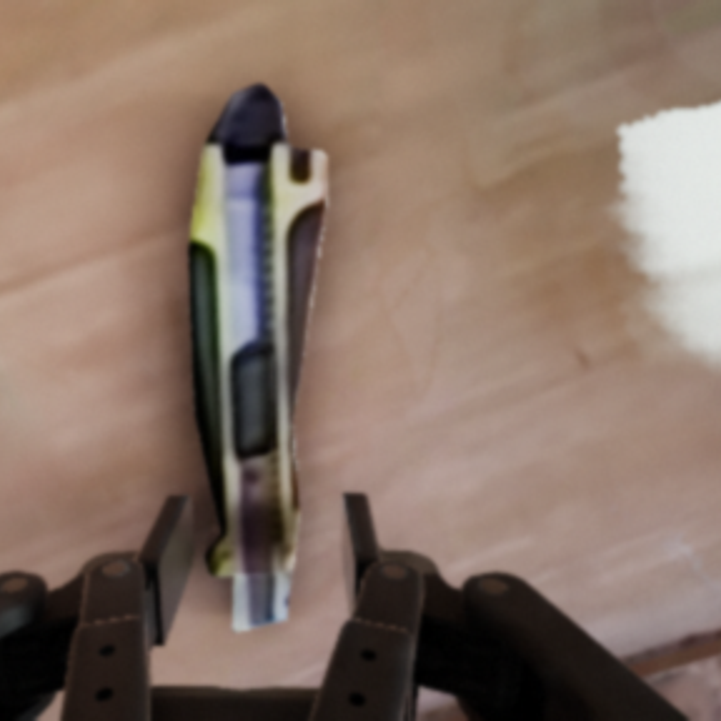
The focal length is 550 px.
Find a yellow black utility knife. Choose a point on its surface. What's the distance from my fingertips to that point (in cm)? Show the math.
Where the fingertips would meet: pixel (267, 522), depth ≈ 16.3 cm
Yellow black utility knife: pixel (241, 234), depth ≈ 14.4 cm
Ahead = object depth − fingertip depth = 14.4 − 16.3 = -1.9 cm
Right of the fingertips ≈ -0.6 cm
Down from the fingertips ≈ -8.1 cm
Straight-line distance = √(ahead² + right² + down²) = √((-1.9)² + (-0.6)² + (-8.1)²) = 8.3 cm
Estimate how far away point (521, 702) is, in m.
0.108
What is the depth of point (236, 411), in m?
0.153
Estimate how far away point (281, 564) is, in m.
0.168
